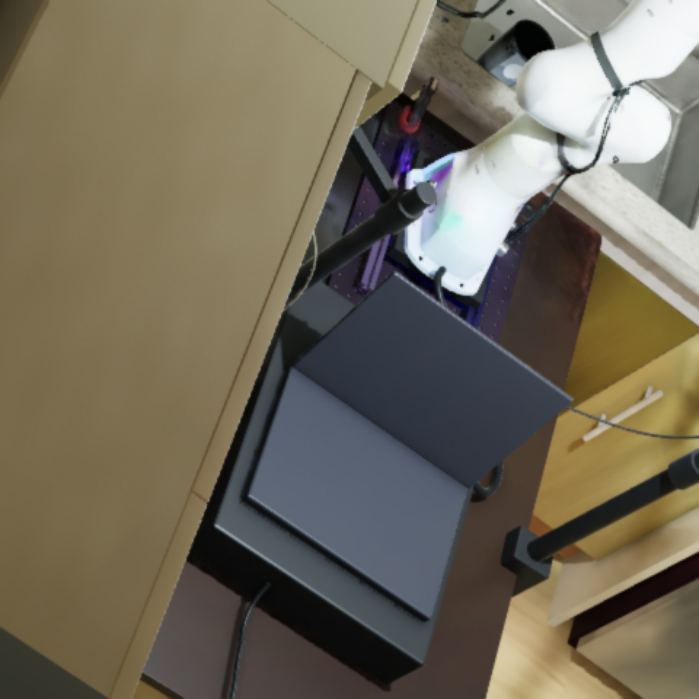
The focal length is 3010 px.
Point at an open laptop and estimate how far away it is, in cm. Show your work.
Pixel: (431, 395)
Edges: (319, 552), (470, 324)
Size in pixels = sqrt((470 - 319)**2 + (552 - 324)**2) = 273 px
True size ~ 37.8 cm
Distance = focal length * true size / size in pixels = 3010 * 37.8 / 273 = 416.8 cm
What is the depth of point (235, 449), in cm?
416.0
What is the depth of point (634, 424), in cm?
534.3
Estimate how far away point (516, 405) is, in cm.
423.9
